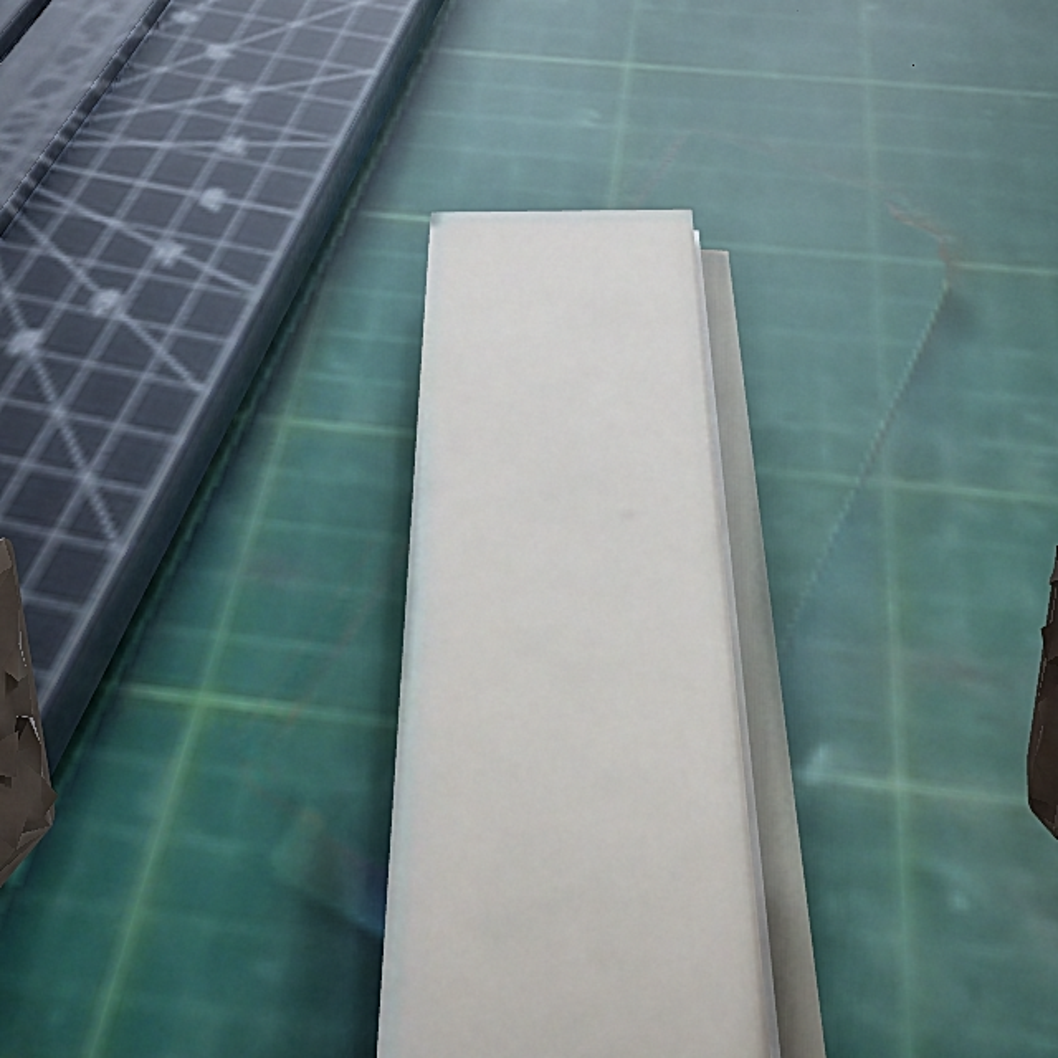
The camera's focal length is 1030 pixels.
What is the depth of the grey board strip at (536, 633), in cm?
12.9
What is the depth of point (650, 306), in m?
0.16
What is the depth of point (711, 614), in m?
0.13
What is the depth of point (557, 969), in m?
0.11
